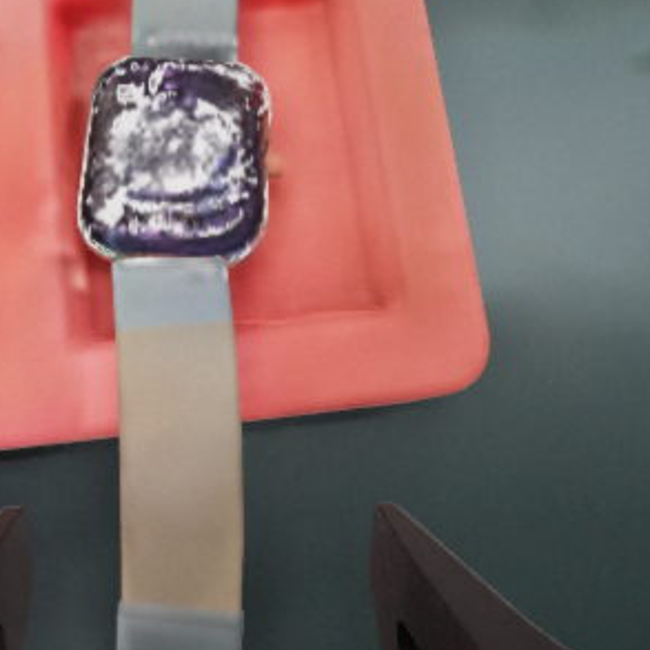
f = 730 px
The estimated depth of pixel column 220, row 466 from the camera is 12.4 cm.
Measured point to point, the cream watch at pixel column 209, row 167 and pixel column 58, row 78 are 3.6 cm apart.
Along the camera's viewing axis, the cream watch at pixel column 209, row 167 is 12.9 cm out.
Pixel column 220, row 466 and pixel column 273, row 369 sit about 1.9 cm from each other.
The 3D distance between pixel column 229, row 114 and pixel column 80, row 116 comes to 3.3 cm.
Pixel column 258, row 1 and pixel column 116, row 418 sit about 8.9 cm from each other.
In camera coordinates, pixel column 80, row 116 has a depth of 13.9 cm.
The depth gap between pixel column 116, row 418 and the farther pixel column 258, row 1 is 2.1 cm.
